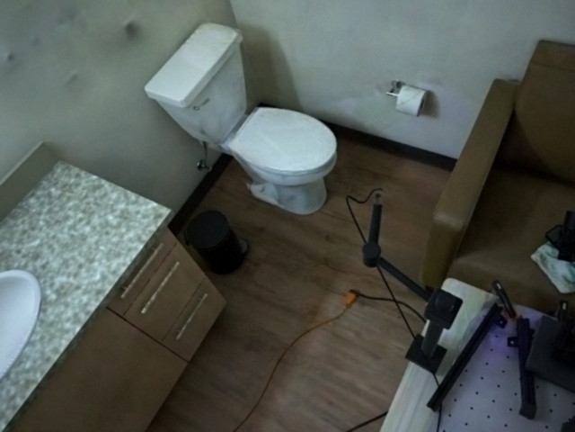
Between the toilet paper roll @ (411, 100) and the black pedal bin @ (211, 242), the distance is 110 cm.
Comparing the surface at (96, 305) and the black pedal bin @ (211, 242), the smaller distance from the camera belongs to the surface at (96, 305).
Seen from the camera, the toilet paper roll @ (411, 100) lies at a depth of 192 cm.
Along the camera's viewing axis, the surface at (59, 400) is 129 cm out.
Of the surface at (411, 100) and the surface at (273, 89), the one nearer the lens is the surface at (411, 100).
